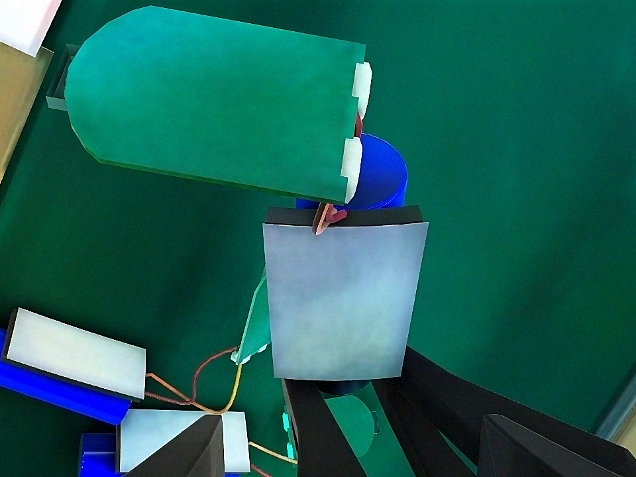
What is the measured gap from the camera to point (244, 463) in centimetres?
32.5

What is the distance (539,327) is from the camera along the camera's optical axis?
377 millimetres

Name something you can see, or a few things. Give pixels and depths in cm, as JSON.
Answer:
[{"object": "white backing paper", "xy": [120, 361], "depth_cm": 30.4}]

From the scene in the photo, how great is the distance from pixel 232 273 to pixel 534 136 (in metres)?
0.143

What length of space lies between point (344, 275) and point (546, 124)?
22.5cm

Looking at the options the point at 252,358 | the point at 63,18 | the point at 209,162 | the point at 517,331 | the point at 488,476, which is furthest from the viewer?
the point at 517,331

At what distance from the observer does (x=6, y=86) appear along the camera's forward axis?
0.838 feet

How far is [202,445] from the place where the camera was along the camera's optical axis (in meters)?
0.102

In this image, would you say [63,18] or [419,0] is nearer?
[63,18]

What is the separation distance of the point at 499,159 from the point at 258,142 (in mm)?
253

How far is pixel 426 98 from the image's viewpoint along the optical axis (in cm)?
31.5

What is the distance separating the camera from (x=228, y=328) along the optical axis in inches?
12.91

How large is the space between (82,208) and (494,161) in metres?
0.172

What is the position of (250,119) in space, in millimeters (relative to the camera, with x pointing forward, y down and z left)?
(101, -15, 9)

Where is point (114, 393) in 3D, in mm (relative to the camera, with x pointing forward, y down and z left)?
(294, 59, 77)

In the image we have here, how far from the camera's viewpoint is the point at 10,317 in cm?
29.4

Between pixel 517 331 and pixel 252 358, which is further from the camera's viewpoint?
pixel 517 331

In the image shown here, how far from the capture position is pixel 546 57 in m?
0.325
